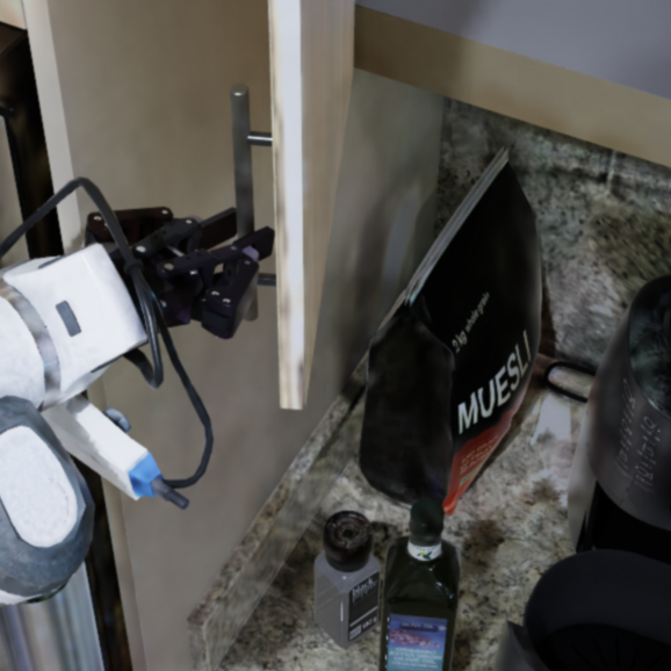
What's the camera's distance to the cabinet door at pixel (322, 89)?
Answer: 3.6 ft
Calculate the distance from the surface at (442, 481) to the dark glass bottle at pixel (419, 578).
Answer: 1.0 ft
Tell me the distance between the small spice jar at pixel (348, 603) and the black pouch at pixel (417, 401).
Answer: 0.8 ft
Camera distance of the dark glass bottle at pixel (419, 578)?
Answer: 4.8 ft
